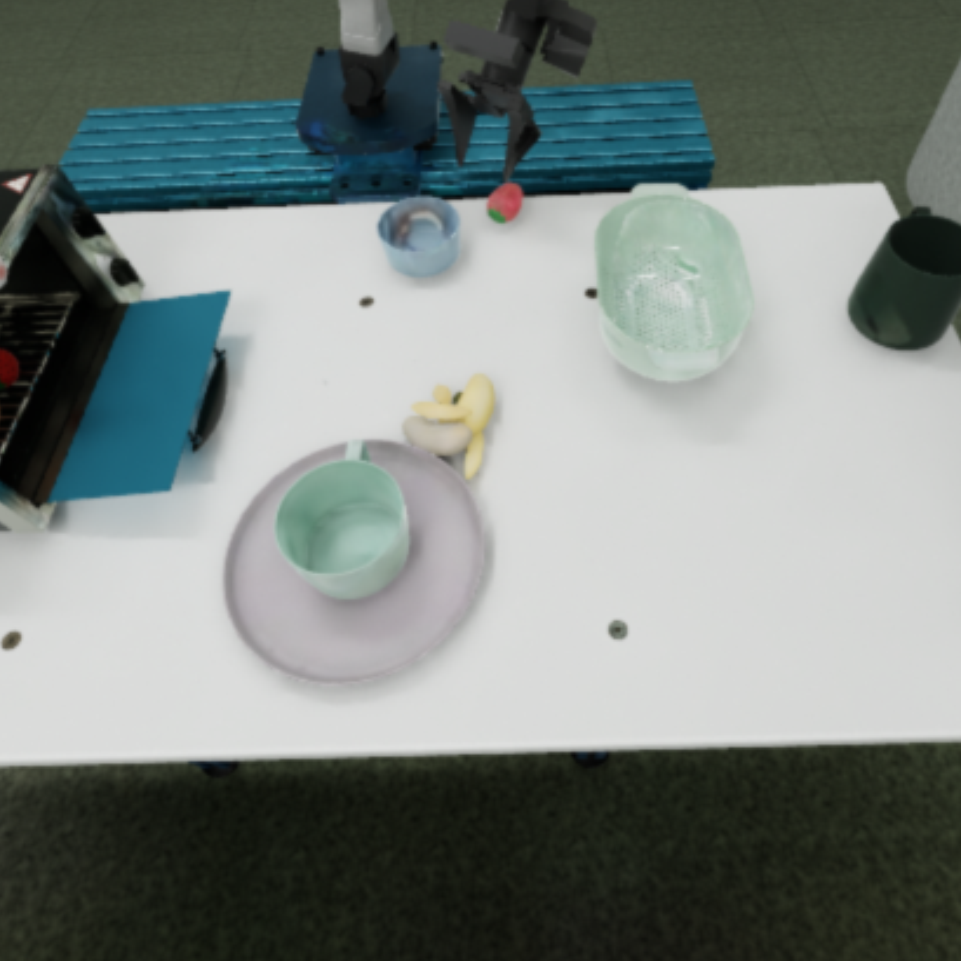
For a two-finger grasp, how wide is the green colander @ [720, 278]? Tell me briefly. -> Looks like 7.5 inches.
Edge to edge, how wide is the green cup @ [339, 515]? Tell me briefly. -> Best guess: 5.2 inches.
How far is the green cup @ [339, 515] from the green colander @ [720, 278]? Tell me briefly. -> About 22.0 inches, straight-line.
Depth to the green colander @ [720, 278], please. Tell me briefly. -> 36.8 inches.
What is the depth value of the green cup @ [339, 515]? Tell me briefly. -> It's 30.8 inches away.
